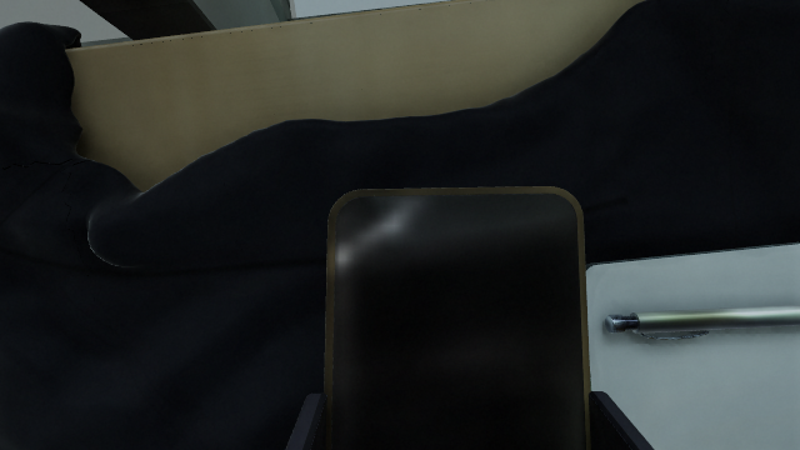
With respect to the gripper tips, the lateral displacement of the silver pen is fourteen centimetres to the right.
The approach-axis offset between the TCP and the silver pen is seven centimetres.
